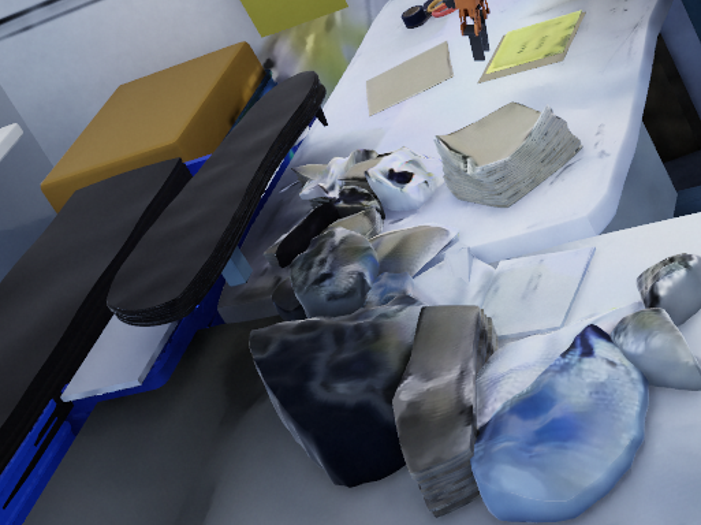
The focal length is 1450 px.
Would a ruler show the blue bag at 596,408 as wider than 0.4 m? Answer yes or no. No
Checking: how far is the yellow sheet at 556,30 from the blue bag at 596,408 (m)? 1.21 m
